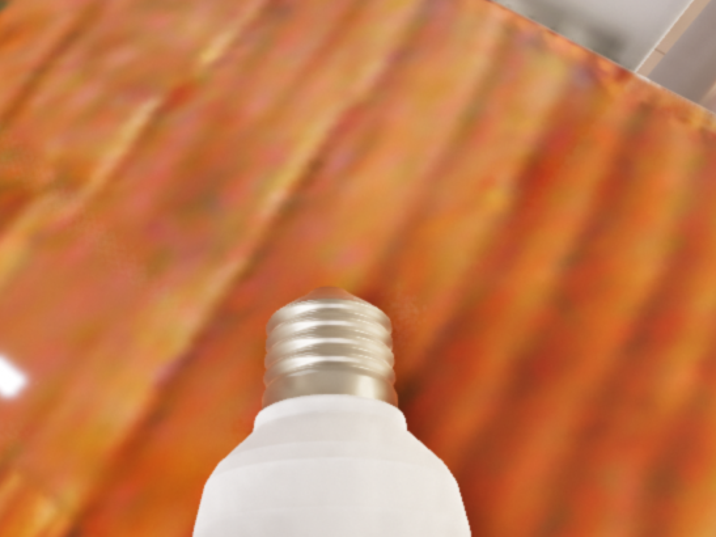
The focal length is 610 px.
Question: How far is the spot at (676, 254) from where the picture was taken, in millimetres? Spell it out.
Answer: One hundred fifty-eight millimetres

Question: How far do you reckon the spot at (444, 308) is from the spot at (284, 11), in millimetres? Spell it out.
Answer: Ninety-eight millimetres

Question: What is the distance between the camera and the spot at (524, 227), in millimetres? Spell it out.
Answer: One hundred fifty-eight millimetres

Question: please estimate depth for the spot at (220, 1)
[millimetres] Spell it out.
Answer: One hundred seventy-five millimetres

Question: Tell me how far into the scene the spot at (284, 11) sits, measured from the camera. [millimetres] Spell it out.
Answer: One hundred seventy-five millimetres

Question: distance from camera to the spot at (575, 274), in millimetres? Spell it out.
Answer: One hundred fifty-five millimetres

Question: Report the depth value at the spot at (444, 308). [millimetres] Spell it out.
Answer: One hundred fifty-one millimetres

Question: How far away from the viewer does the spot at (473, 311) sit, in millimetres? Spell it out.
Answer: One hundred fifty-one millimetres

